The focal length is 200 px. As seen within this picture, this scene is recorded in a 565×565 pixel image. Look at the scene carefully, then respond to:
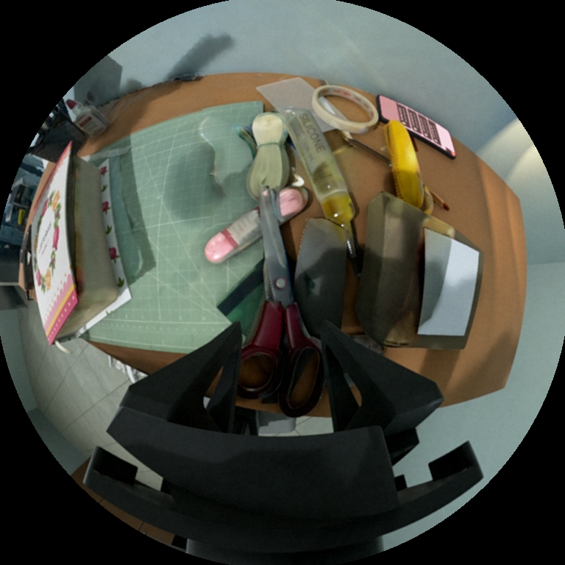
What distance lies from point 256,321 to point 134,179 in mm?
229

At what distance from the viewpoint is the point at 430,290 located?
137mm

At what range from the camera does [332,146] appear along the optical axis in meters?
0.18

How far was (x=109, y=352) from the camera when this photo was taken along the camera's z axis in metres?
0.17

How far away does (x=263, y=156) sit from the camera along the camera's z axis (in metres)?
0.16

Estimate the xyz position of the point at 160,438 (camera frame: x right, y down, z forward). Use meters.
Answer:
(-0.028, 0.036, 0.030)

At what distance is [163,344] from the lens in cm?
17.4

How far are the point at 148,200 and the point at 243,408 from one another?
759 millimetres

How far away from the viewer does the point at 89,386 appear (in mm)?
867

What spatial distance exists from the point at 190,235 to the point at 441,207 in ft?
0.98

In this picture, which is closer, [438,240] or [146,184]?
[438,240]

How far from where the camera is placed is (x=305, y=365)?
178mm

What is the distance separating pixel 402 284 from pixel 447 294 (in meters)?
0.06

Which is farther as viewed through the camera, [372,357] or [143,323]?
[143,323]

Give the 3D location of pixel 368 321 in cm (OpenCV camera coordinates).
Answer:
(7.0, 3.1, 14.8)

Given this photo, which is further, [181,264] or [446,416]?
[446,416]

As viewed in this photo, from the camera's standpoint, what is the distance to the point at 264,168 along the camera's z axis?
16.5 cm
